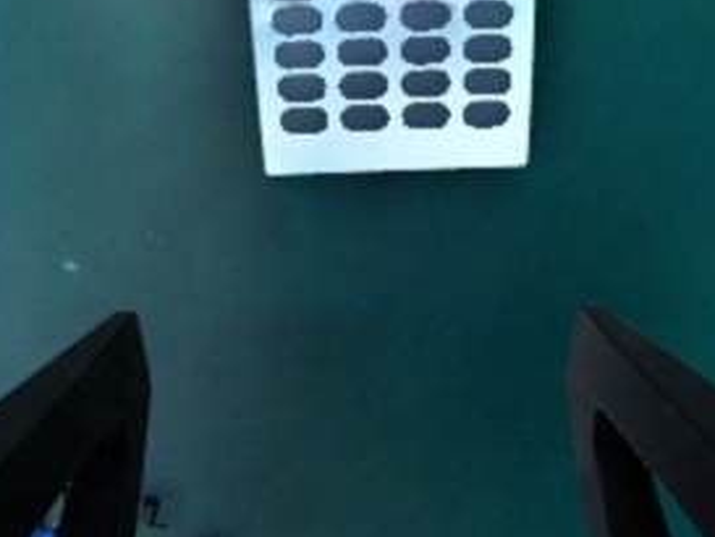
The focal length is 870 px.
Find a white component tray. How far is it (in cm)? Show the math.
Location: (336, 74)
Edge pixels: (254, 54), (533, 44)
Size in pixels = sqrt((533 - 254)**2 + (54 - 44)**2) = 279 px
Actual size ~ 4.4 cm
Distance from the camera = focal length * actual size / size in pixels = 870 * 4.4 / 279 = 13.7 cm
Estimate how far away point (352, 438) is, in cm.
18.8
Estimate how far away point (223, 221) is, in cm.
16.1
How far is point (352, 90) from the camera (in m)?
0.139
